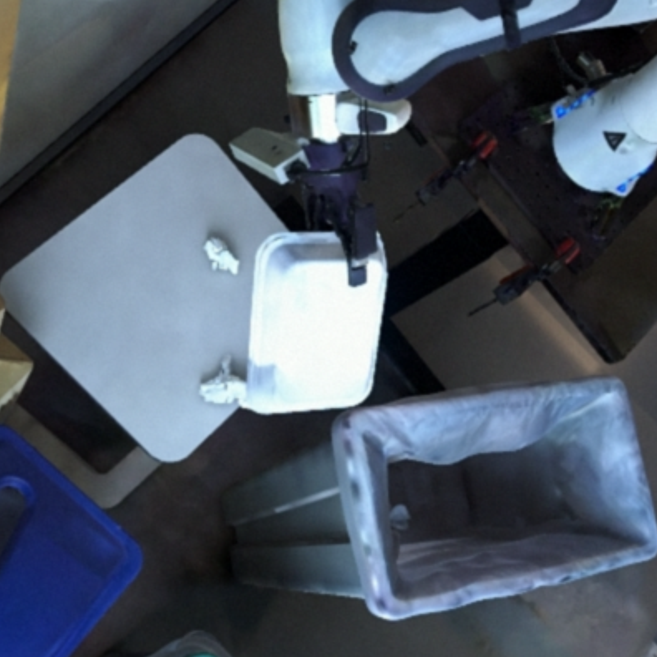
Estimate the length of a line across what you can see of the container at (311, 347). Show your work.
Actual size ≈ 21.4 cm
Edges: (311, 409), (323, 232)
Size in pixels = √((323 - 311)² + (409 - 232)²) = 177 px
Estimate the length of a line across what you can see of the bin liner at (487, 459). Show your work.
Actual size ≈ 30.1 cm
Edges: (472, 386), (516, 593)
Size in pixels = √((516 - 472)² + (593 - 386)²) = 212 px
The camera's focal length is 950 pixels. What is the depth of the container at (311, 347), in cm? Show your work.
Depth = focal length · actual size / size in pixels = 950 · 21.4 / 177 = 114.9 cm
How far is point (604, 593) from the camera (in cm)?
230.2
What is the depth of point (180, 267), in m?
1.390
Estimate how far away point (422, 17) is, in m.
0.856
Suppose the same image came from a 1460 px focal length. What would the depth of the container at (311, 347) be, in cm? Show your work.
Depth = focal length · actual size / size in pixels = 1460 · 21.4 / 177 = 176.5 cm
